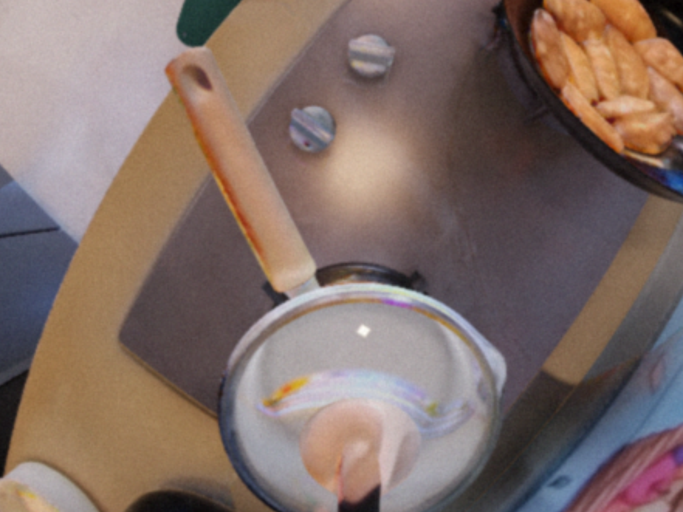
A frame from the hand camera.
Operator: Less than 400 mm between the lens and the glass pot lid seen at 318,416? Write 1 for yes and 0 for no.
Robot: 1
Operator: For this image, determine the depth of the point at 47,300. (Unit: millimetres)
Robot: 813
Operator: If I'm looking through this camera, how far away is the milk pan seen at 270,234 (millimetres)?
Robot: 225
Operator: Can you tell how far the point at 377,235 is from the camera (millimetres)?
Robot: 378
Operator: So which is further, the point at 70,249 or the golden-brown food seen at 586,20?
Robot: point at 70,249
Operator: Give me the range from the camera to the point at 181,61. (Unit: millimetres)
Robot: 193
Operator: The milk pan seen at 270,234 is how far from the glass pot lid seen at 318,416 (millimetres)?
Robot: 111
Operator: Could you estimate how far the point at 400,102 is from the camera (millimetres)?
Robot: 362
